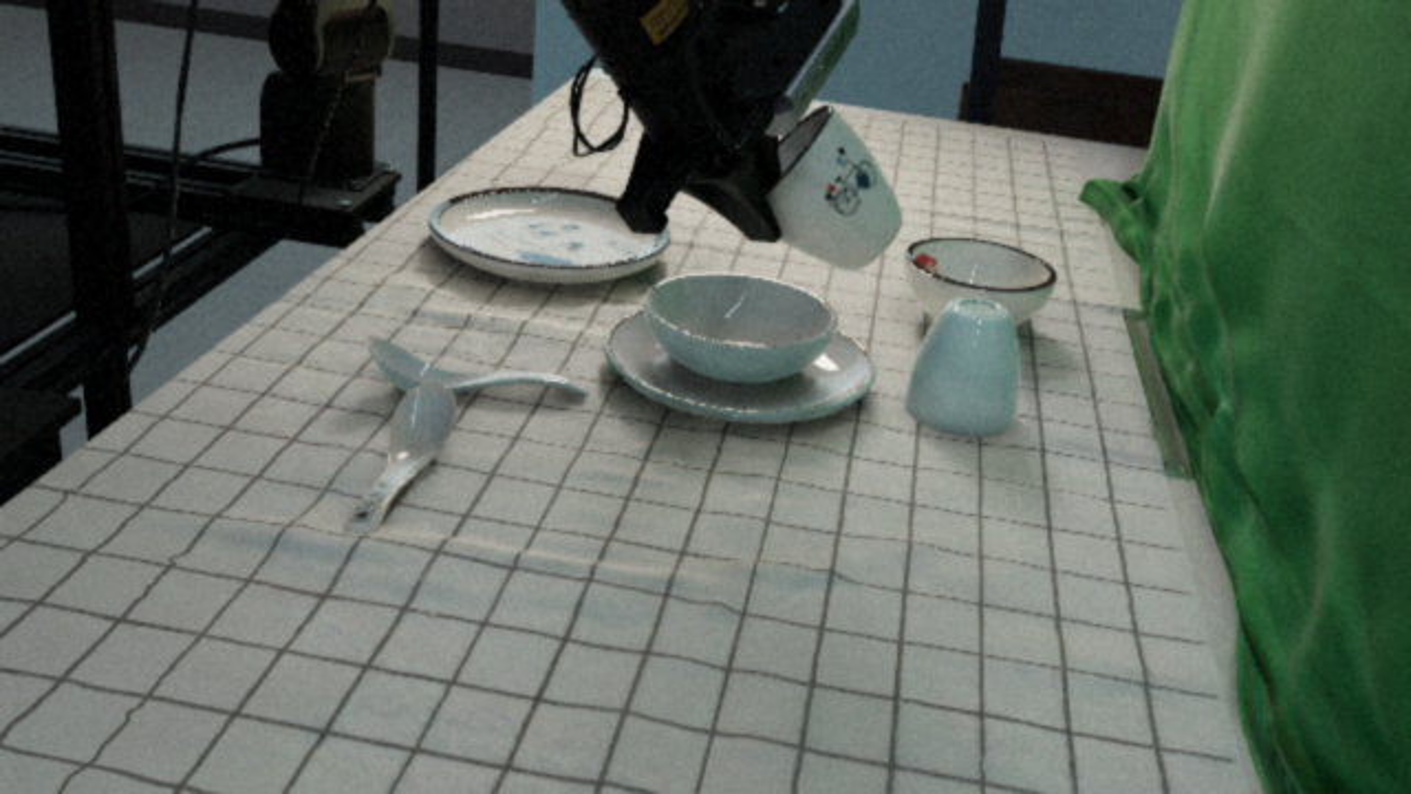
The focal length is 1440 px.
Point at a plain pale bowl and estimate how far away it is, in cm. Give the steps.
Pixel: (688, 314)
Edges: (648, 328), (837, 328)
Size in pixels = 837 - 648 = 189 px
Actual size ≈ 12.1 cm
Distance from the camera = focal length × actual size / size in pixels = 1440 × 12.1 / 189 = 92.2 cm
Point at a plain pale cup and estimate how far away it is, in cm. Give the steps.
Pixel: (971, 362)
Edges: (954, 434), (982, 298)
Size in pixels = √((982 - 954)² + (434 - 298)²) = 139 px
Actual size ≈ 9.0 cm
Distance from the camera = focal length × actual size / size in pixels = 1440 × 9.0 / 139 = 93.2 cm
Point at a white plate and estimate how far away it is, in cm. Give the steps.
Pixel: (536, 252)
Edges: (432, 233), (669, 233)
Size in pixels = 669 - 432 = 237 px
Actual size ≈ 18.5 cm
Distance from the camera = focal length × actual size / size in pixels = 1440 × 18.5 / 237 = 112.4 cm
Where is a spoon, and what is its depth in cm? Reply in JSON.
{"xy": [406, 448], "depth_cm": 81.6}
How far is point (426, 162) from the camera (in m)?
1.892
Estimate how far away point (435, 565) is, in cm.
71.1
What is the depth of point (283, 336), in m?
0.943
